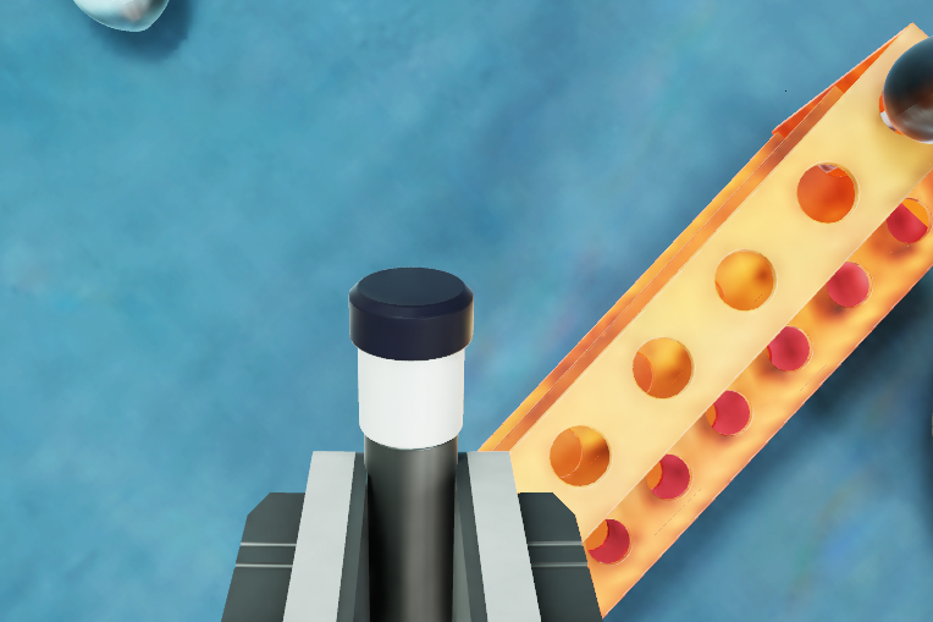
Along the gripper's pointing direction, how far is the fingertip plane from the orange rack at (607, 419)? No need to be exact.
=> 4 inches.
So is the orange rack left of the fingers, or right of them?
=> Right.
